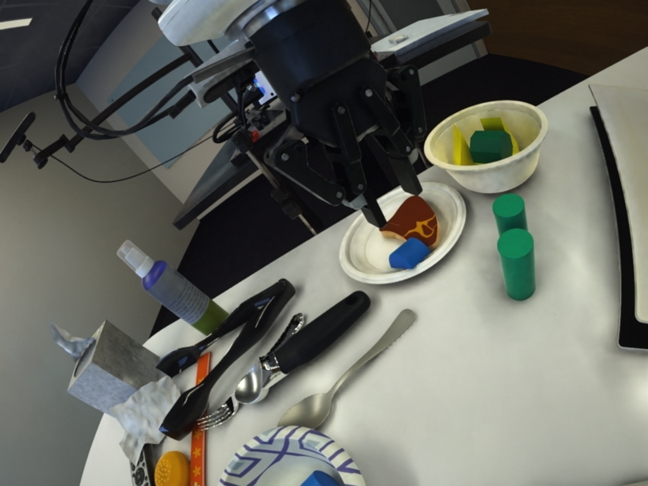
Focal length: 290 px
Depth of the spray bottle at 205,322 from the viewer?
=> 15.3in
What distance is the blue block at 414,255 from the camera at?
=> 10.8in
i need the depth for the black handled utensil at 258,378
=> 11.8in
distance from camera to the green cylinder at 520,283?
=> 7.4in
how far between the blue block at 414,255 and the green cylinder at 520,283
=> 4.3in
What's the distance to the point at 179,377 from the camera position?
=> 15.7in
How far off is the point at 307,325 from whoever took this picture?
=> 11.6in
